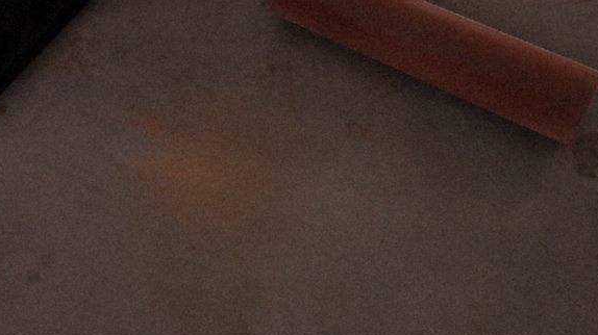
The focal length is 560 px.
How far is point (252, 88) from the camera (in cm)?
46.6
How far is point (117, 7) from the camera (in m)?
0.518
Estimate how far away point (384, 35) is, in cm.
42.1
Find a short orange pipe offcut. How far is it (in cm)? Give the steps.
Location: (512, 79)
Edge pixels: (416, 77), (444, 9)
Apparent span = sqrt((444 - 416)**2 + (77 - 9)**2) = 74 px
Real span ~ 5.6 cm
Depth = focal length * real span / apparent span = 560 * 5.6 / 74 = 42.4 cm
